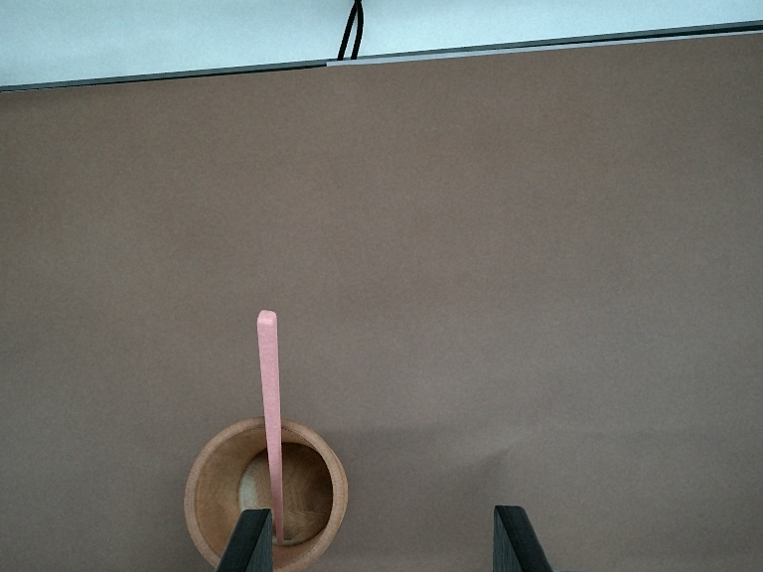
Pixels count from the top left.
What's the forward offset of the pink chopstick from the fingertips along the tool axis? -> 173mm
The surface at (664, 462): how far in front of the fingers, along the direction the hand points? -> 302mm
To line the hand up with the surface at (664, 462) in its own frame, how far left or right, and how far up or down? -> 199mm right; 87mm down
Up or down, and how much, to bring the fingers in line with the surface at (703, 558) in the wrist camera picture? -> 147mm down
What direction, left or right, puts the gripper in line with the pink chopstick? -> left
